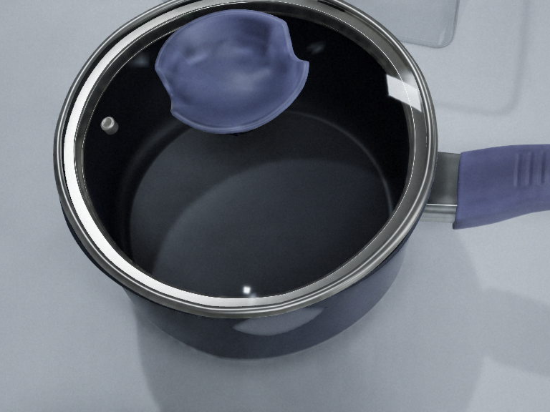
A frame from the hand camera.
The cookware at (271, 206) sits 31.6 centimetres from the camera.
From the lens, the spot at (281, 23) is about 31.2 centimetres away.
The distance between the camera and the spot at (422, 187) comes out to 32.5 centimetres.
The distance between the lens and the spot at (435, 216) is 34.7 centimetres.
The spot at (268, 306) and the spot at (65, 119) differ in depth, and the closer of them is the spot at (268, 306).
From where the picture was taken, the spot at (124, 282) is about 31.6 centimetres away.
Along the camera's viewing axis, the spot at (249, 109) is 31.1 centimetres out.
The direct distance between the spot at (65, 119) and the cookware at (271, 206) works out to 10.6 centimetres.
